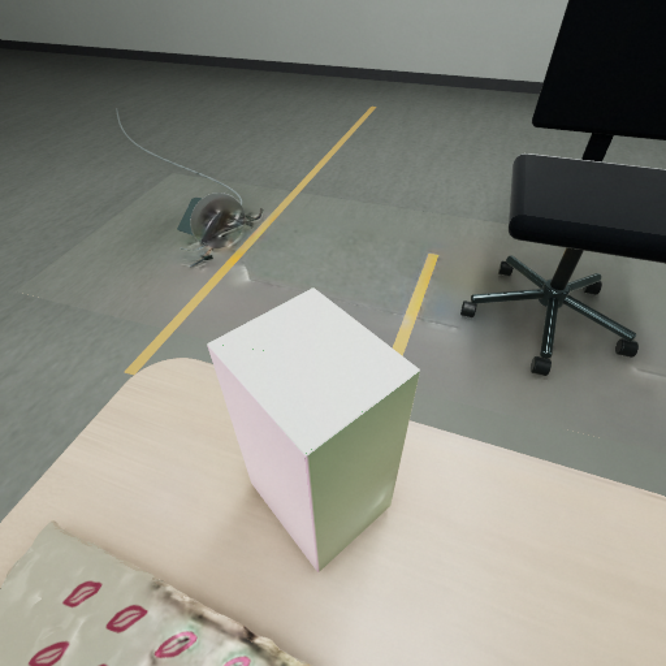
What's the depth of point 255,280 in this frame? Roughly is fine. Tell me briefly.
Roughly 170 centimeters.

Which is farther away in this picture, the office chair at 578,89 or point 55,617? Answer in a sentence.
The more distant is the office chair at 578,89.

Is point 617,38 or is point 325,632 the farther one from the camera? Tell me briefly.
Probably point 617,38.

